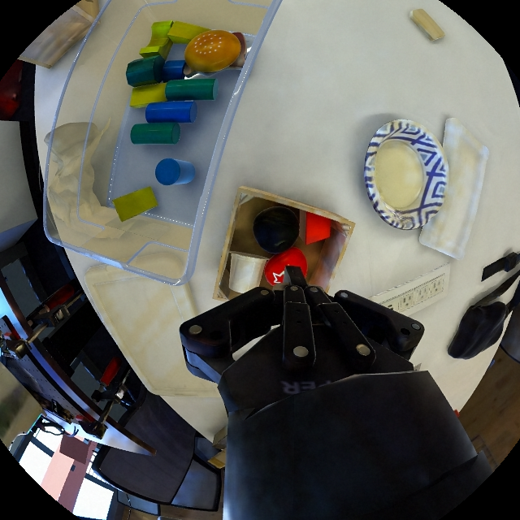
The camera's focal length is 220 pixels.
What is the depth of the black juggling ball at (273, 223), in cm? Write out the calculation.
True size ≈ 5.2 cm
Endpoints: (266, 208), (287, 250)
Size in pixels = √((287 - 266)² + (250 - 208)²) = 47 px
Distance from the camera = focal length × true size / size in pixels = 220 × 5.2 / 47 = 24.3 cm
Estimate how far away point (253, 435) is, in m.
0.04
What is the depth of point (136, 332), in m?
0.34
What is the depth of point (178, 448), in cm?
61.0
